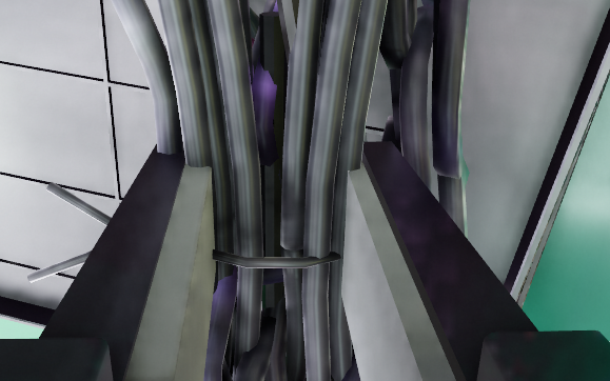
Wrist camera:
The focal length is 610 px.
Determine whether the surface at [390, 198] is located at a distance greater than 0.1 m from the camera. No.
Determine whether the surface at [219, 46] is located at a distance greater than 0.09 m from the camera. No.
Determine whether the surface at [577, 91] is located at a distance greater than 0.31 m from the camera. No.
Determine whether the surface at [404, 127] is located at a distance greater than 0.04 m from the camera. Yes.
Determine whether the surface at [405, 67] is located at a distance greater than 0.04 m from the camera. Yes.
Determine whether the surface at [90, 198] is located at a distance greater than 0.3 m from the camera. No.
